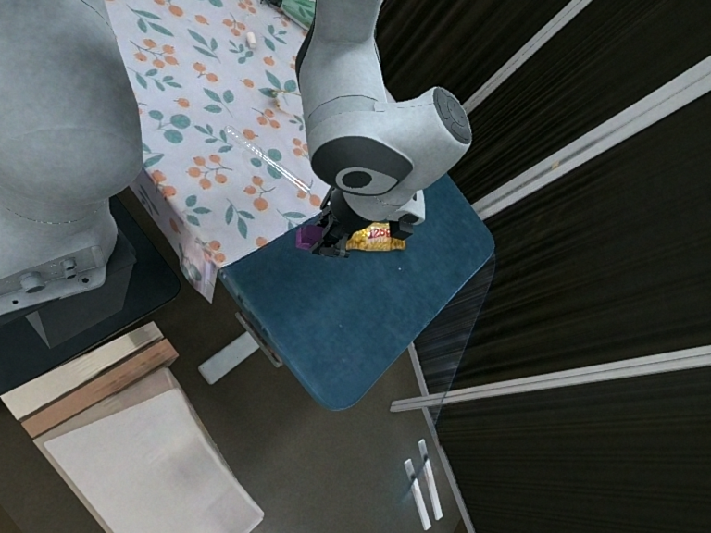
Of the two, the purple block @ (305,239) and the glass tube @ (288,176), which one is farther back?
The glass tube
How far back from the lens is point (706,406)? A rough figure will do. Write numbers in words.
Seventy-nine centimetres
What is the Euclidean distance between the glass tube @ (288,176) and the purple block @ (305,239)? A rough figure will do. Write numbers in words.
Nineteen centimetres
So how far away from us is point (517,356) in this picture? A rough figure will do. Write numbers in words.
One hundred fourteen centimetres
How far does the camera sit from point (453,374)? A rough figure will do. Write numbers in words.
One hundred thirty-four centimetres
Report the depth value at point (271,85). A rough figure will do. Write numbers in words.
Eighty-nine centimetres
What's the distance from my viewpoint to point (515,530)? A rough figure will do. Write numbers in words.
One hundred twenty-two centimetres
distance camera point (499,291)
A rough figure will do. Write numbers in words.
One hundred eighteen centimetres
